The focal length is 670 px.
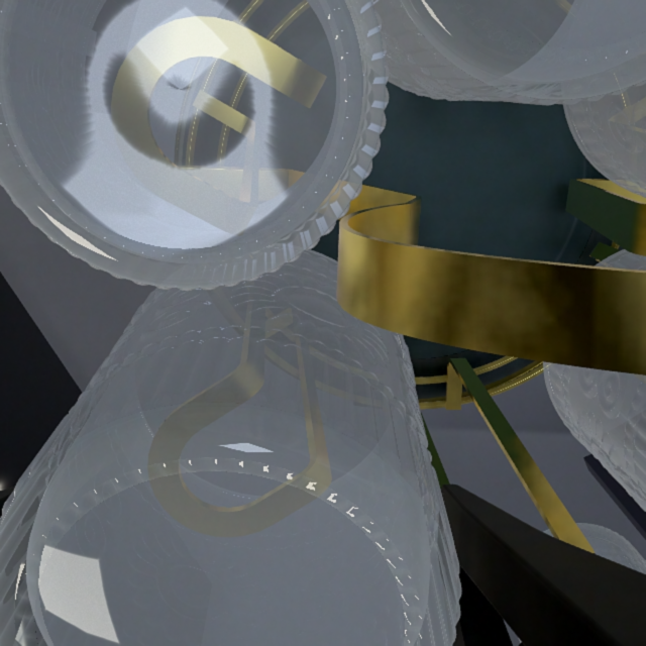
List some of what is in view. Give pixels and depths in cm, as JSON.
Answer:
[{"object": "gold cup rack", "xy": [513, 325], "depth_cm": 8.2}]

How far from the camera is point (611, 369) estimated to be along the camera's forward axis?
0.079 metres

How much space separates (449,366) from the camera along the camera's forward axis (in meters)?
0.275

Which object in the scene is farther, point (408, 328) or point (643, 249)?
point (643, 249)

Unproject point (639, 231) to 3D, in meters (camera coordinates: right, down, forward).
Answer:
(0.076, -0.022, 0.160)

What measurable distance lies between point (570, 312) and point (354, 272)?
31mm

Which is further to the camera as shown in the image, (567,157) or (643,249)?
(567,157)

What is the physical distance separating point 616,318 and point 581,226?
222 millimetres

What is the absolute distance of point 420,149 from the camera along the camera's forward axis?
27.2 cm

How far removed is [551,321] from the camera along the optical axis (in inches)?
3.13

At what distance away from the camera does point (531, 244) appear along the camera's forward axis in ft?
0.936

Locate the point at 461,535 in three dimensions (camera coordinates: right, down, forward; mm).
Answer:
(21, 32, 101)

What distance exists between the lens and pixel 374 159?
0.894 ft

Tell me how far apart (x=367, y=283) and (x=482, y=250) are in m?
0.203

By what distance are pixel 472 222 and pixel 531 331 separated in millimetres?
209

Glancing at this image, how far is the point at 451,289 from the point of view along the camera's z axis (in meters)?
0.084

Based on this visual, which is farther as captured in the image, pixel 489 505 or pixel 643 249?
pixel 643 249

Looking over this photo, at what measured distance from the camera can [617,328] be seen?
0.077 metres
